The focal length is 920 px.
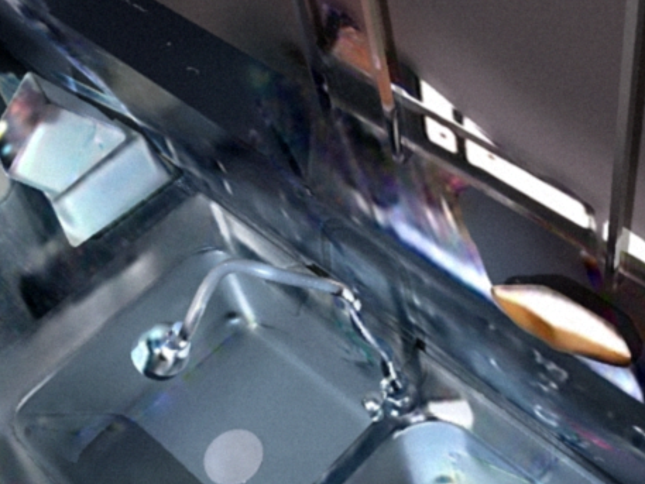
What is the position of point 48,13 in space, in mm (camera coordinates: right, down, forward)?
(-387, -325, 1373)

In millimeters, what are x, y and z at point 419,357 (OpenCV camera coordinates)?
(120, 142, 1122)

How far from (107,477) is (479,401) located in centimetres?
54.8

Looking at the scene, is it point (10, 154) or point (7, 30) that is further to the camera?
point (7, 30)

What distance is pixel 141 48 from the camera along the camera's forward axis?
4.203 feet

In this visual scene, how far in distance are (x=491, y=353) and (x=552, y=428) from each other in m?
0.114

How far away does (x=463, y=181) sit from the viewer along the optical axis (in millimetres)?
1025

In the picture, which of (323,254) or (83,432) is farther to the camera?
(83,432)

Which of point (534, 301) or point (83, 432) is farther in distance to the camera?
point (83, 432)

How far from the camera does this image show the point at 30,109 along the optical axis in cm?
129.3

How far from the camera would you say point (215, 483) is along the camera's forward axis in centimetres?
125.9

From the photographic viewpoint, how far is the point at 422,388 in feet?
3.592

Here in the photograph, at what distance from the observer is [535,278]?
3.039ft

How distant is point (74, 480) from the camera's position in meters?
1.279

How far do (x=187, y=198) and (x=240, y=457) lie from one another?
0.382 metres

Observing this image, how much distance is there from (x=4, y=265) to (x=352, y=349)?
21.00 inches

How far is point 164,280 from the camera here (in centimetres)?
129.1
